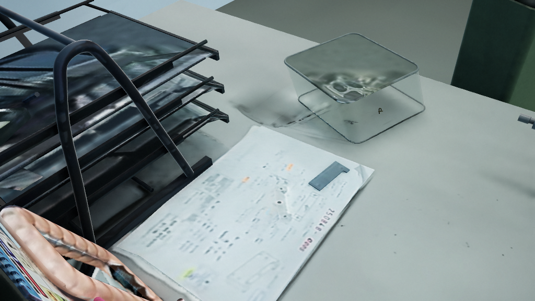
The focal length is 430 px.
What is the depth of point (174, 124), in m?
0.66
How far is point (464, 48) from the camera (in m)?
0.88
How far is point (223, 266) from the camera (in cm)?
54.1
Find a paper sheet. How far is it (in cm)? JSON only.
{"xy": [247, 245], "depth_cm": 56.2}
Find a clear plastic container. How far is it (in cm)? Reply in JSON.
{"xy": [353, 92], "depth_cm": 67.2}
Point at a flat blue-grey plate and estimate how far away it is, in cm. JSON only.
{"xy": [322, 181], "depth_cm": 63.7}
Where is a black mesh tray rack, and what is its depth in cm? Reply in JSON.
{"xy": [97, 124], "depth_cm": 57.7}
